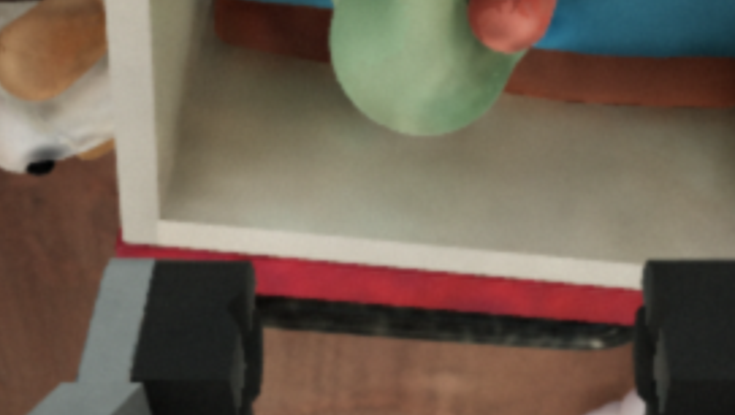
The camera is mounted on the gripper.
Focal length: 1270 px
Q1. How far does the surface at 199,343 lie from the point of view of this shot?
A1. About 12.4cm.

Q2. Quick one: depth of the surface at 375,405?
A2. Somewhere near 36.6cm.

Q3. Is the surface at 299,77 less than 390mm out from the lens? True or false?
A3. true

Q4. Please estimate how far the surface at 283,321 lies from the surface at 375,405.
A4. It's about 9.6cm.

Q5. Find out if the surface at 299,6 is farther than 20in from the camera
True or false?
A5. false

